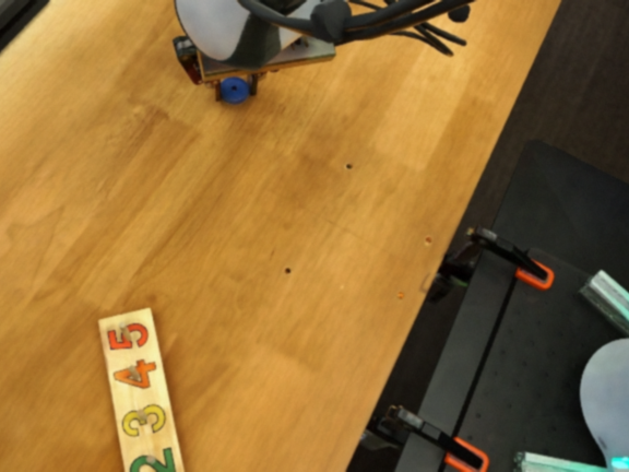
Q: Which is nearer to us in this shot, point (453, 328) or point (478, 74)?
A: Point (453, 328).
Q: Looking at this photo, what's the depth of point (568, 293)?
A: It's 715 mm away.
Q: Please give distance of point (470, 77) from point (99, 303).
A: I'd say 560 mm.
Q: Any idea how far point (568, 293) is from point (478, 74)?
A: It comes to 320 mm.
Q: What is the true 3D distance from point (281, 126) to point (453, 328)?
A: Just about 321 mm.
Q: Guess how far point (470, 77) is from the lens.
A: Roughly 837 mm from the viewpoint.
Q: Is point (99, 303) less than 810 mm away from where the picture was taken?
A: Yes.
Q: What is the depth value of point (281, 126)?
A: 765 mm from the camera.
